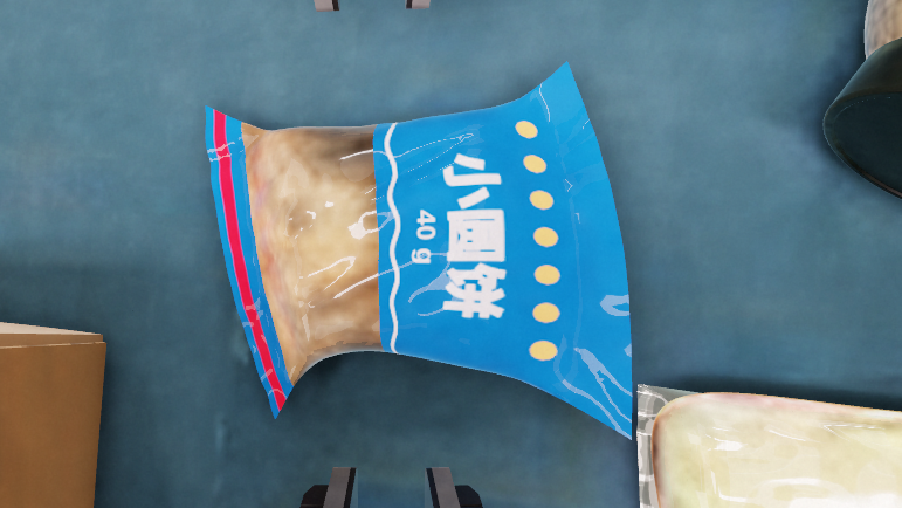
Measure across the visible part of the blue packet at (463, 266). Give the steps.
True size ≈ 13.3 cm
Opposite edges: (234, 295), (623, 247)
Apparent size = √((623 - 234)² + (295 - 247)²) = 392 px
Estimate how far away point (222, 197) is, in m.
0.218
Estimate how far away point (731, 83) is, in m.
0.211
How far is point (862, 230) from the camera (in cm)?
20.2
